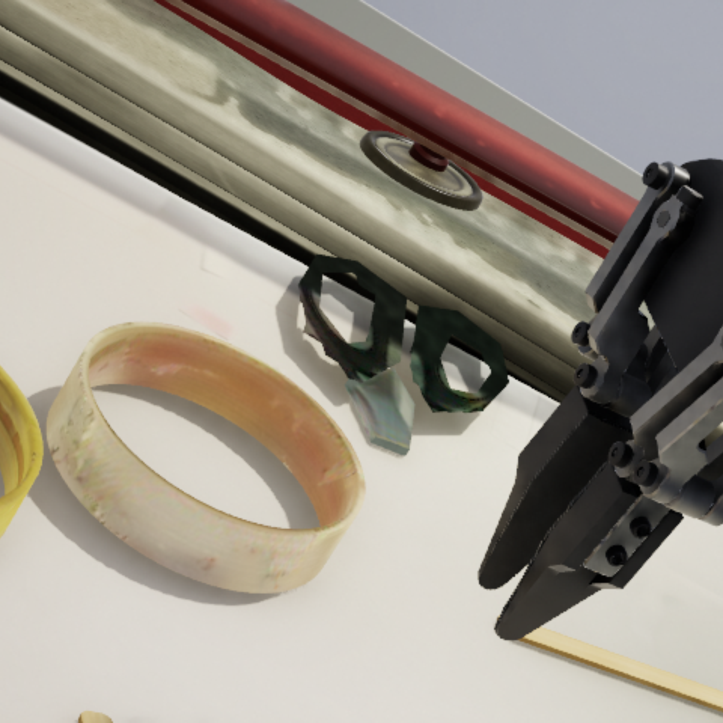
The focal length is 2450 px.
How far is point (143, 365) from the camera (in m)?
0.725
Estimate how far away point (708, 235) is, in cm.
60.7
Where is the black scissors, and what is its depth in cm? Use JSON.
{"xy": [393, 427], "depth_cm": 78.8}
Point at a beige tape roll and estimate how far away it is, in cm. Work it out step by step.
Pixel: (262, 568)
Edges: (67, 376), (340, 540)
Size in pixels = √((340 − 67)² + (540 − 376)²) = 318 px
True size ≈ 8.8 cm
Distance from the camera = focal length × true size ÷ size in pixels = 2450 × 8.8 ÷ 318 = 67.8 cm
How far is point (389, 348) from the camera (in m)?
0.816
